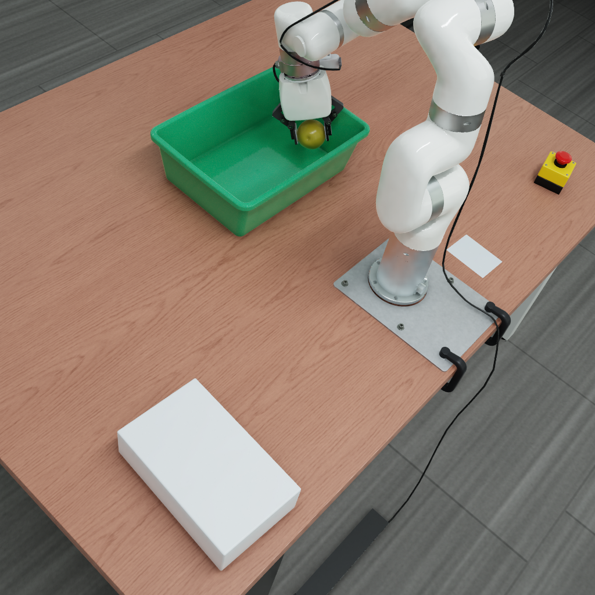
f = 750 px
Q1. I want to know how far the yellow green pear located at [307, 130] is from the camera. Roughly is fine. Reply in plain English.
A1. Maybe 1.6 m.

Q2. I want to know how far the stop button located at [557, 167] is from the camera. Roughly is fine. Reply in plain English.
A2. Maybe 1.8 m.

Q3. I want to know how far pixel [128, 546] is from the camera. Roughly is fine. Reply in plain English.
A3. Maybe 1.2 m.

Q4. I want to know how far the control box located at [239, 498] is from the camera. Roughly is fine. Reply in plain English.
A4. Maybe 1.2 m.

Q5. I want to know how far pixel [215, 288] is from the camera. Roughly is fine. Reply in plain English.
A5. Maybe 1.5 m.

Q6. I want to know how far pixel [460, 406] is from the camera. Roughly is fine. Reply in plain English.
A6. Maybe 2.3 m.

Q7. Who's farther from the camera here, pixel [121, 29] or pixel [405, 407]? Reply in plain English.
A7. My answer is pixel [121, 29].

